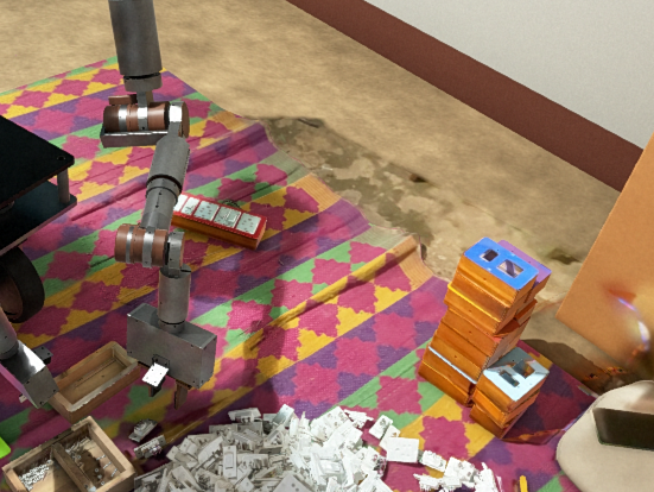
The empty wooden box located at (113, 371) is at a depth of 1.46 m.
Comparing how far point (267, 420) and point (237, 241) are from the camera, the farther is point (237, 241).
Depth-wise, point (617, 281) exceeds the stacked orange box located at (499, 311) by 0.25 m.
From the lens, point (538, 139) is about 2.34 m away.
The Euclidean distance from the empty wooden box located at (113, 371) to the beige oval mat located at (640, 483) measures 0.99 m.
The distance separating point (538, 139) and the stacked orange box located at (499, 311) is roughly 1.08 m.
